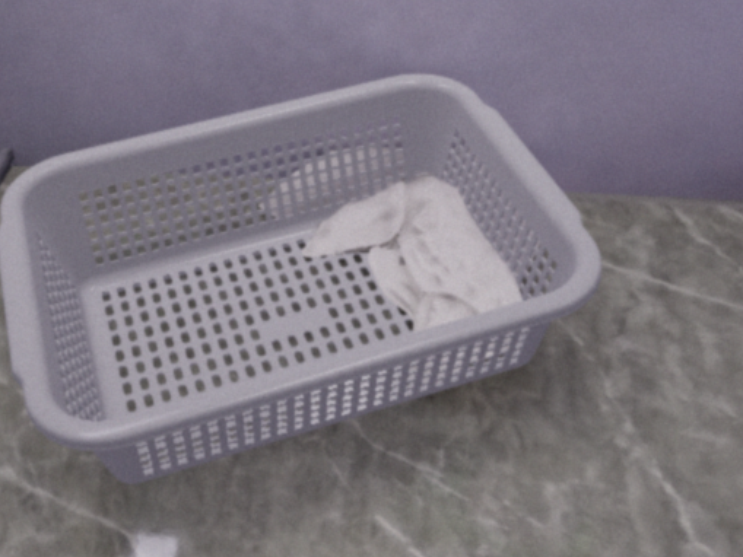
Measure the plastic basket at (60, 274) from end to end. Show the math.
Real span ≈ 36.6 cm
Edges: (9, 346), (553, 180)
Span in the image = sqrt((553 - 9)^2 + (346 - 180)^2) = 569 px
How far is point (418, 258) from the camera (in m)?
0.763
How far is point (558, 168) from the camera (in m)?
0.862
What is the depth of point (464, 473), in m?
0.656
